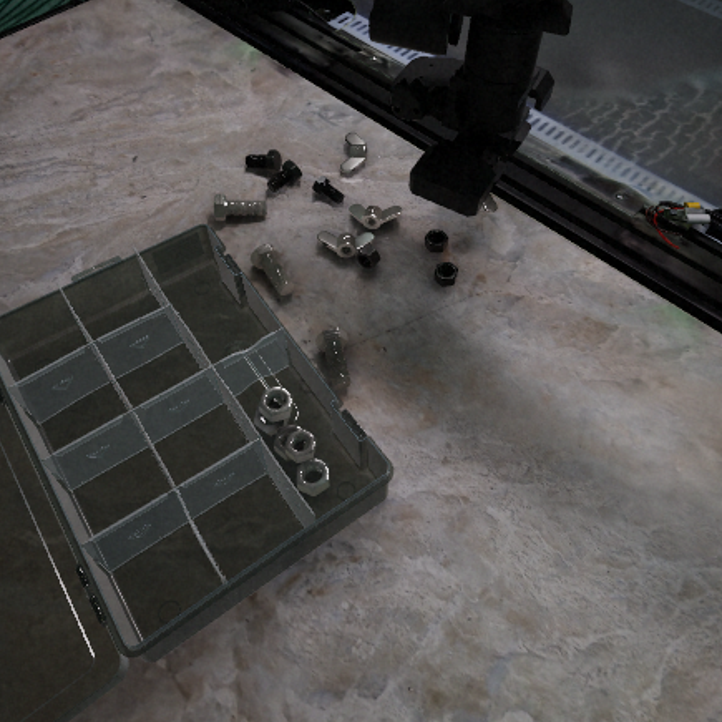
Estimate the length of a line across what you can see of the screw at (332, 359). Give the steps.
Real size ≈ 5.2 cm
Edge pixels: (330, 328), (335, 389)
Size in pixels = √((335 − 330)² + (389 − 328)²) = 61 px
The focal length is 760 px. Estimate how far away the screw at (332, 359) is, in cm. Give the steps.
Depth = focal length × real size / size in pixels = 760 × 5.2 / 61 = 64.8 cm
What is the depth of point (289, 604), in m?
0.521
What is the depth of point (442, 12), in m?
0.558
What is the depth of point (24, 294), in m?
0.678
